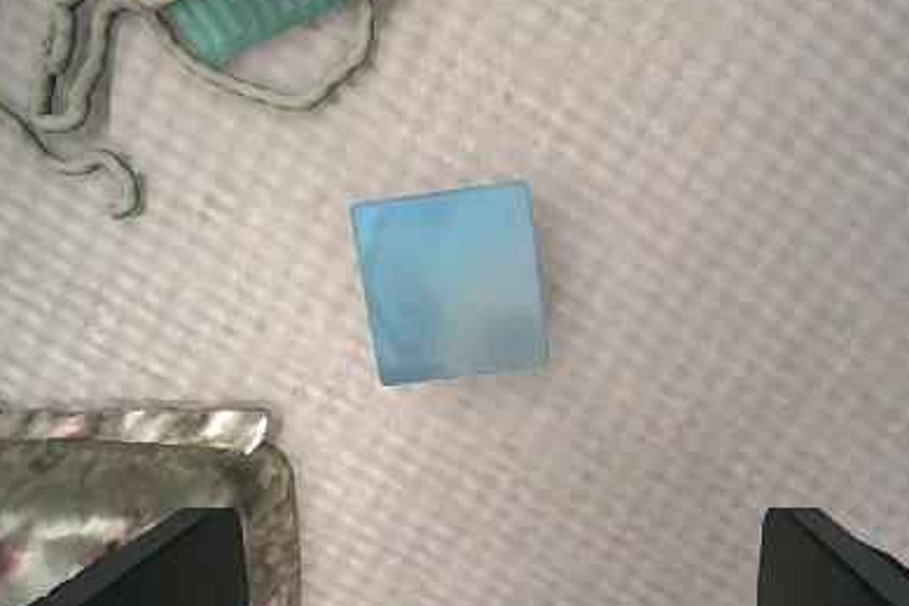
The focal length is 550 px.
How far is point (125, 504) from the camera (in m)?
0.190
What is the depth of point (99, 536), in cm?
18.7
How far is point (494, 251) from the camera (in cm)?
15.1
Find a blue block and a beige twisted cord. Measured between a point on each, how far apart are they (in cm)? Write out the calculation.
Blue block: at (463, 319), depth ≈ 15.5 cm
Beige twisted cord: at (134, 3), depth ≈ 18.1 cm
Offset across the image ≈ 15.4 cm
Depth offset = 18.1 - 15.5 = 2.6 cm
Distance = √(offset across the image² + depth offset²) = √(15.4² + 2.6²) = 15.6 cm
